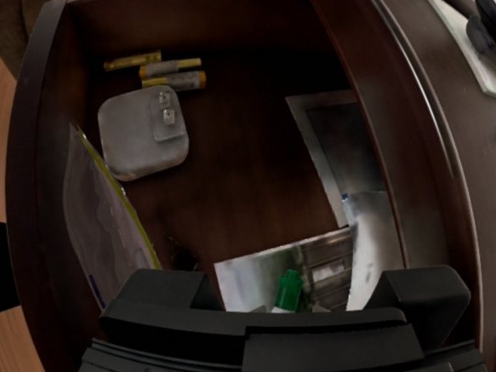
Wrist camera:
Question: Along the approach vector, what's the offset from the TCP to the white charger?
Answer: Approximately 4.2 centimetres

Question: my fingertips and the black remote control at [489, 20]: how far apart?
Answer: Approximately 28.4 centimetres

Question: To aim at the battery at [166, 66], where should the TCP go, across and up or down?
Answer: Left 9.3 centimetres, then up 15.2 centimetres

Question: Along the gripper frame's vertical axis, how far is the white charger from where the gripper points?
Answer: Up 11.5 centimetres

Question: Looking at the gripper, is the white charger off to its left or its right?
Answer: Left

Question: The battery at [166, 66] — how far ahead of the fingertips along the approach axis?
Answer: Approximately 7.8 centimetres

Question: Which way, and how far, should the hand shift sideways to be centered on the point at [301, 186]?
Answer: Right 0.9 centimetres

